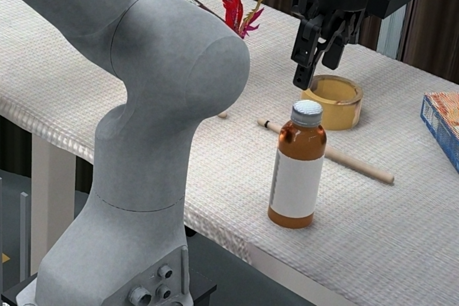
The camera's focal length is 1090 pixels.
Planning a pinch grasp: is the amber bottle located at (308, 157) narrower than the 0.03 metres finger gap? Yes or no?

No

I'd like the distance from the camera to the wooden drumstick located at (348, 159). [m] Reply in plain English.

The wooden drumstick located at (348, 159) sits 1.62 metres from the camera.

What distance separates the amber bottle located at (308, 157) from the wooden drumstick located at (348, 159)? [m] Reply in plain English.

The distance from the amber bottle located at (308, 157) to the wooden drumstick located at (348, 159) is 0.22 metres.

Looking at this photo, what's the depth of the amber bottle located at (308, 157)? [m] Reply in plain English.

From the lens, the amber bottle located at (308, 157) is about 1.42 metres away.

